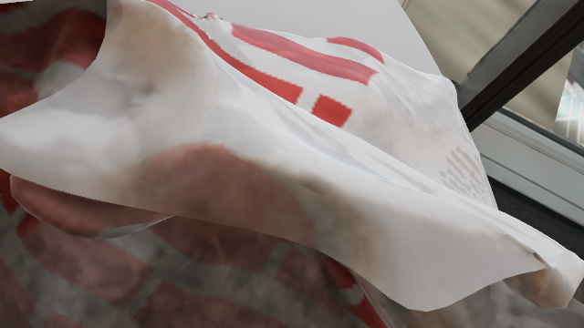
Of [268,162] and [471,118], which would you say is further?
[471,118]

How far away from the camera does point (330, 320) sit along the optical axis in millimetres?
222

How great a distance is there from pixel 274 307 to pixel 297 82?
10.8 cm

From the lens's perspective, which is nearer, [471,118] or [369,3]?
[369,3]

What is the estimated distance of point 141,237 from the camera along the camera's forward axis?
22.0cm

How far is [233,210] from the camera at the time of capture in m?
0.077

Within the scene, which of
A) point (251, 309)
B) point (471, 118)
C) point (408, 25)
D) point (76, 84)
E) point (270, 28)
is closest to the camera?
point (76, 84)

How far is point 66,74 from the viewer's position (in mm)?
104

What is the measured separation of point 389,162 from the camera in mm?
115

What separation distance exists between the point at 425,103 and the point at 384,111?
3.4 centimetres

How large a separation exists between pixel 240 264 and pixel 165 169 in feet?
0.483

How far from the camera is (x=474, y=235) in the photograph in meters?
0.073

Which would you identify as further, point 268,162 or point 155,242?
point 155,242

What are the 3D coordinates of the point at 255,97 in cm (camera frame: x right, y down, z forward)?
(-0.8, -1.6, 10.3)

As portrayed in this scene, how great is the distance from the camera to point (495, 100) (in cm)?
100.2

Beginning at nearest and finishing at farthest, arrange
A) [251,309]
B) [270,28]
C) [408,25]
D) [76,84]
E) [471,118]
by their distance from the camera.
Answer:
[76,84]
[251,309]
[270,28]
[408,25]
[471,118]

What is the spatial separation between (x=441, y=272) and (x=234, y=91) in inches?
2.00

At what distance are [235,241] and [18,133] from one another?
148 millimetres

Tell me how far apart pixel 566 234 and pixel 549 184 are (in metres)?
0.152

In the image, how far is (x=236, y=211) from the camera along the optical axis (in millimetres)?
77

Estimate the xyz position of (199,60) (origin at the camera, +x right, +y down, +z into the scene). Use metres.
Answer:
(-0.019, -0.022, 0.094)

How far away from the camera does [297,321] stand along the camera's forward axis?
21.3cm

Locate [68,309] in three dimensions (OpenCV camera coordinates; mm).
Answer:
(-94, 62, 188)
